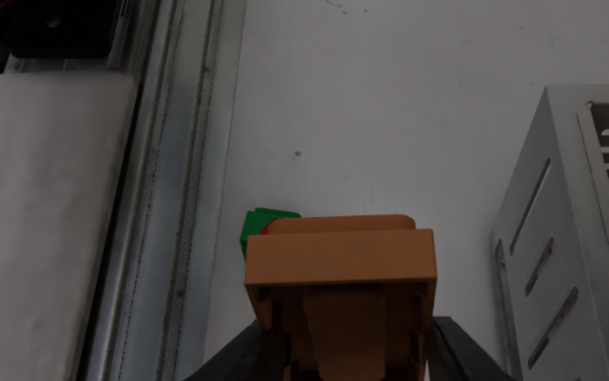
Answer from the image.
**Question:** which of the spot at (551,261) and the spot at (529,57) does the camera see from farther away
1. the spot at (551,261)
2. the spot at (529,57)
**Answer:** 2.

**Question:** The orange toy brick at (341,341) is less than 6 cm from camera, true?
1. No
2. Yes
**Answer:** 1.

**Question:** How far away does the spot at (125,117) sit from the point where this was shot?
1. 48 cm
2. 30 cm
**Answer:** 1.

